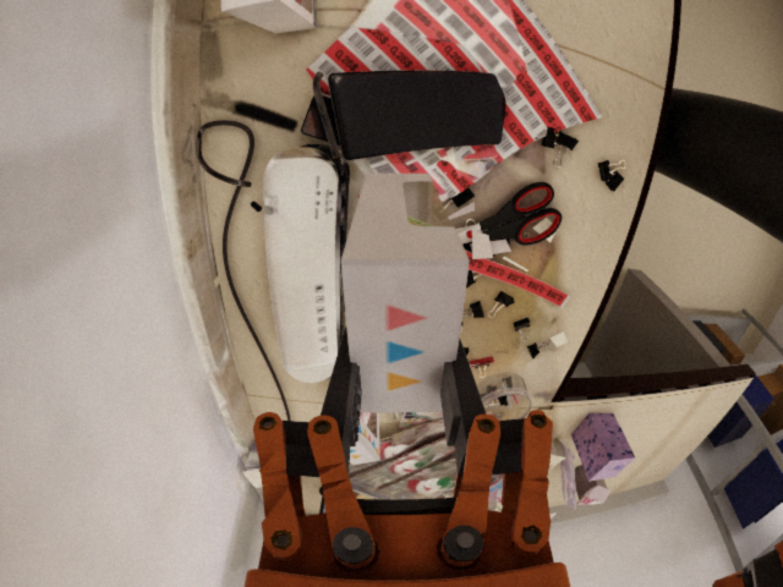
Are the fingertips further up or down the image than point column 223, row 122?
Down
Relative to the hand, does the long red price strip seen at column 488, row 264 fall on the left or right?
Right
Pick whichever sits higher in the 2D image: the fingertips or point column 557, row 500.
The fingertips
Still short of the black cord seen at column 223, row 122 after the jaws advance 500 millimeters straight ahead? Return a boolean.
False
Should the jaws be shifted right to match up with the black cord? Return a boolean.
False
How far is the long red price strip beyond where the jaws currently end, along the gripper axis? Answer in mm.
Roughly 256 millimeters
